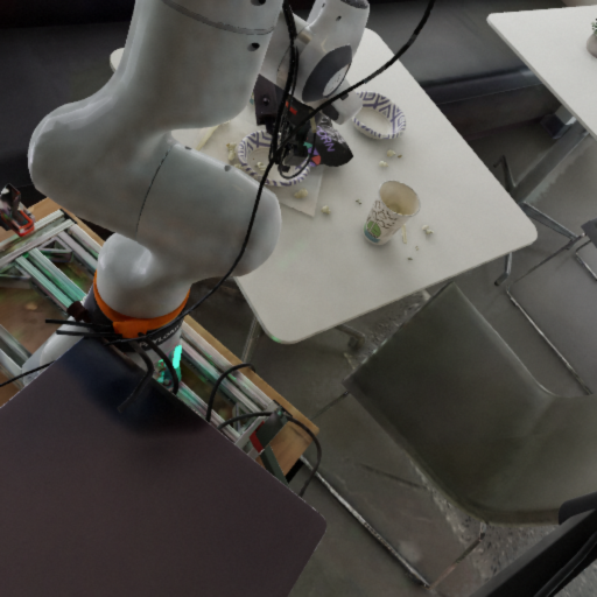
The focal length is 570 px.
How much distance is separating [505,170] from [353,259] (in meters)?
1.697

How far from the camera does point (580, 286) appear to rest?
2451 mm

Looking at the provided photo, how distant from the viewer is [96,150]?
504mm

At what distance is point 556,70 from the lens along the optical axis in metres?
1.805

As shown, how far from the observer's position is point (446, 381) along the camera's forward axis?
56.34 inches

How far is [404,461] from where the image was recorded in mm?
1770

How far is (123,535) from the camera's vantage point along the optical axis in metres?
0.580

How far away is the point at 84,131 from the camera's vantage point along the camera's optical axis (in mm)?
507

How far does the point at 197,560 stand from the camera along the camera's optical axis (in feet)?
1.935

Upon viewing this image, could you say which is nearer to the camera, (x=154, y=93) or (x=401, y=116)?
(x=154, y=93)

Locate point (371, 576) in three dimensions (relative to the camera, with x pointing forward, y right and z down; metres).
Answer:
(1.561, 0.198, 0.756)

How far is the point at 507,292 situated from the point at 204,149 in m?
1.540

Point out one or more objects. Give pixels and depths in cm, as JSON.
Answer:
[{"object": "grey chair", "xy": [473, 412], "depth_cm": 142.7}, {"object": "patterned paper bowl", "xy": [379, 125], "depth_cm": 138.4}, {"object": "paper cup", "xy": [385, 229], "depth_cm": 112.5}]

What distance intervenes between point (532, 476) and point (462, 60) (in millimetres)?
1568

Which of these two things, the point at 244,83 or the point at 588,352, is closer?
the point at 244,83

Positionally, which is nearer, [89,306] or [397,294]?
[89,306]

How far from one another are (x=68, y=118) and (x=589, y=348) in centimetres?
224.9

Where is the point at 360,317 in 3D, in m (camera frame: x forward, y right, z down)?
(2.006, 0.218, 0.067)
